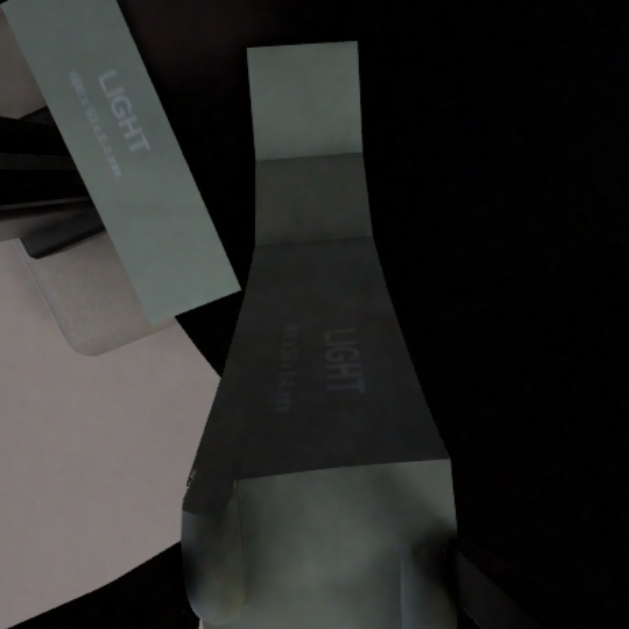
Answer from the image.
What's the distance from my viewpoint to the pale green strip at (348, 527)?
11.6 centimetres

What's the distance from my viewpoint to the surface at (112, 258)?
81.7 centimetres

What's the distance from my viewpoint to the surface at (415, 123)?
27.3 centimetres

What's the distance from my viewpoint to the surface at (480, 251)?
28.6 centimetres

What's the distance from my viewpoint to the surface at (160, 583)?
9.1 centimetres

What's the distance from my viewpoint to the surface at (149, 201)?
28.4 centimetres

